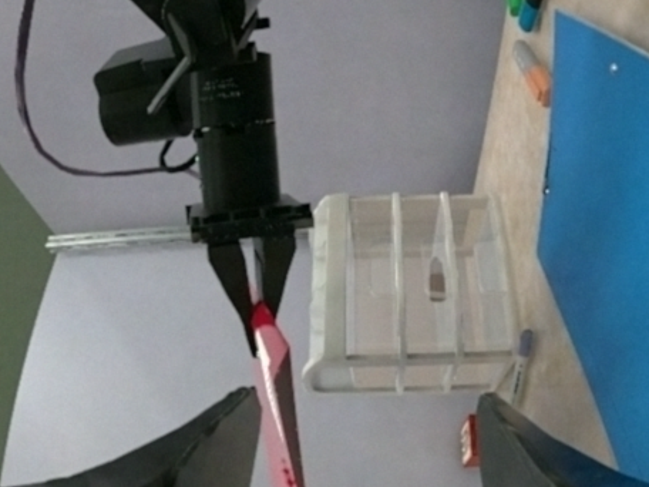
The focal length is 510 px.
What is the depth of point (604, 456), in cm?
32.9
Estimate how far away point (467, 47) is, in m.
0.653
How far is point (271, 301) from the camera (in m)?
0.321
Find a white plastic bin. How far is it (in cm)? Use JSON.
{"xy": [424, 272], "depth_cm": 60.1}
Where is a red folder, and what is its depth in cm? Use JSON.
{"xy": [271, 370], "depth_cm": 20.5}
